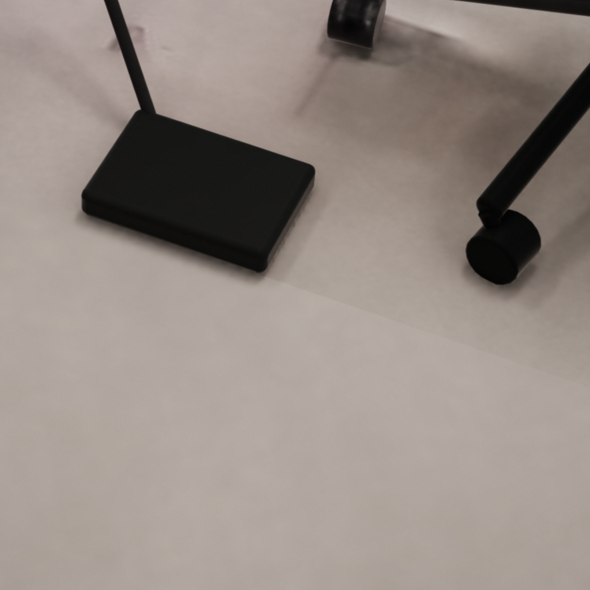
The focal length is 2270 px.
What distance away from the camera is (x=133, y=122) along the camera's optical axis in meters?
2.43

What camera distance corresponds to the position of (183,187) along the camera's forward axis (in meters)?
2.37

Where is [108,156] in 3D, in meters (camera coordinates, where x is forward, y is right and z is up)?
(2.394, -0.197, 0.146)

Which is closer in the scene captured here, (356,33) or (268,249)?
(268,249)

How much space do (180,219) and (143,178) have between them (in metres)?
0.07

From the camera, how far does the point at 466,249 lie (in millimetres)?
2346

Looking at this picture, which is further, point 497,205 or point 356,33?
point 356,33

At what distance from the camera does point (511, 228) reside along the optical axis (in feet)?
7.63

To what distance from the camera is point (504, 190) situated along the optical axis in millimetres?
2323

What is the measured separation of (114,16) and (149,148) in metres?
0.15

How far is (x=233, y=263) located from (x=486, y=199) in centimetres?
26.7

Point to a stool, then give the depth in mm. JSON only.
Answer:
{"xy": [502, 259], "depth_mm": 2321}

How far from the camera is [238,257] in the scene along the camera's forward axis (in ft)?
7.64

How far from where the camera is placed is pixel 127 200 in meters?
2.35

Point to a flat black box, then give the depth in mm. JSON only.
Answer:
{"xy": [151, 171], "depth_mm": 2382}

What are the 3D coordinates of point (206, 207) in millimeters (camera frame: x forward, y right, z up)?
(2352, -92, 90)

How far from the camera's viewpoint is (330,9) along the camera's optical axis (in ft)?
8.37
